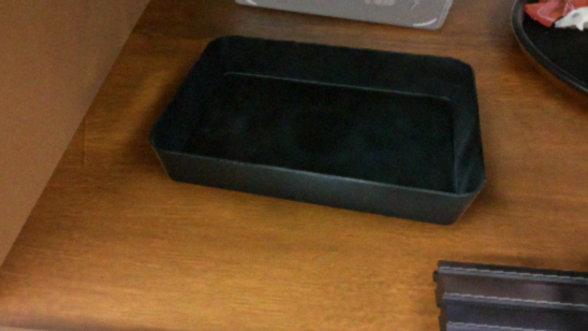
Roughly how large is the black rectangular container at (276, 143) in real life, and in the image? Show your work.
Physical size ≈ 27.5 cm
Edges: (171, 97), (482, 146)
Size in pixels = √((482 − 171)² + (146 − 97)²) = 315 px
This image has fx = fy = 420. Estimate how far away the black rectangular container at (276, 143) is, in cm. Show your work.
Depth = focal length × physical size ÷ size in pixels = 420 × 27.5 ÷ 315 = 36.7 cm
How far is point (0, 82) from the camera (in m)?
0.320
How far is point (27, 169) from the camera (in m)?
0.351
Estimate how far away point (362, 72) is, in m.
0.445
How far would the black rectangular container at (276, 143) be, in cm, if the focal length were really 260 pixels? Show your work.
Depth = focal length × physical size ÷ size in pixels = 260 × 27.5 ÷ 315 = 22.7 cm
